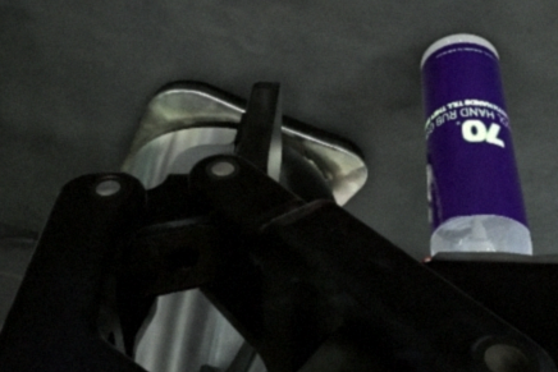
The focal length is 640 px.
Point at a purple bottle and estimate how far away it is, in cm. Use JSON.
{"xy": [483, 189], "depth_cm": 30.2}
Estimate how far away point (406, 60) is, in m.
0.403
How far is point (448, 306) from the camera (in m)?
0.077
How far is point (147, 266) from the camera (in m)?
0.108
